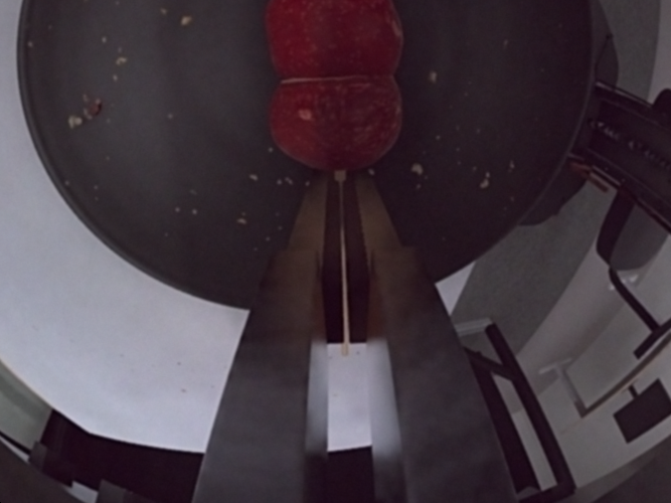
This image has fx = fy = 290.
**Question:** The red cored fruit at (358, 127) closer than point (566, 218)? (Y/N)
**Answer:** Y

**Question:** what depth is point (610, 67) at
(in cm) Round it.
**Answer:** 32 centimeters

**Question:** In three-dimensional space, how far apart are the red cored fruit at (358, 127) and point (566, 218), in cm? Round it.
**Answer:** 141 centimeters

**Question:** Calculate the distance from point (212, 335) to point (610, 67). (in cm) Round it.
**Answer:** 78 centimeters

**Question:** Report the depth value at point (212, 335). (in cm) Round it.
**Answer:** 16 centimeters

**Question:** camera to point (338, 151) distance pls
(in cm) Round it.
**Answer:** 6 centimeters

